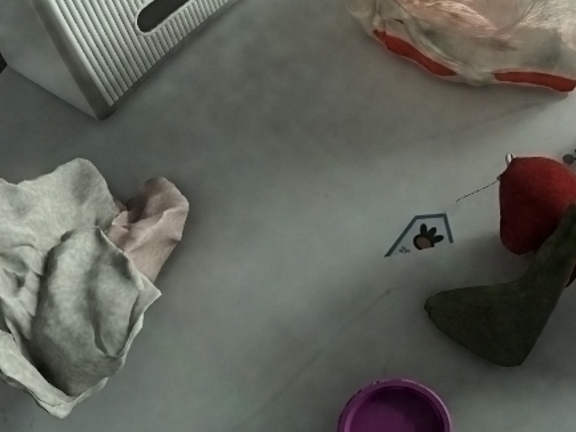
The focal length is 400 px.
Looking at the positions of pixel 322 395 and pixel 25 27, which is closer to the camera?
pixel 322 395

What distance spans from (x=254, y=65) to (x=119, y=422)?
33.1 cm

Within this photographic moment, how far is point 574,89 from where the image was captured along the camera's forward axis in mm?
283

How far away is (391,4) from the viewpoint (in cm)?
26.3

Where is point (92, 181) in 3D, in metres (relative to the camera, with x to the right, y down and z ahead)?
(-0.153, -0.023, 0.284)

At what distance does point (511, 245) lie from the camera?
0.183m

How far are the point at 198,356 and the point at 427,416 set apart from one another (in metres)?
0.147

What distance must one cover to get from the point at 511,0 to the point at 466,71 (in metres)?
0.141

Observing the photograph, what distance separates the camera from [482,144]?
276 mm

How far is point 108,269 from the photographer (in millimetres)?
197

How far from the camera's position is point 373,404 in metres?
0.163

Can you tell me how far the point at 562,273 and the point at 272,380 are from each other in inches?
6.79

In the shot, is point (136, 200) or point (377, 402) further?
point (136, 200)

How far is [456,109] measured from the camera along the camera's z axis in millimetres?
297

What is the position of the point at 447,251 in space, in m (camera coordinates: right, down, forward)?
(0.103, 0.025, 0.242)

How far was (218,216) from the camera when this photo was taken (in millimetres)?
292

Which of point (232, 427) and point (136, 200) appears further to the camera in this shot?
point (136, 200)
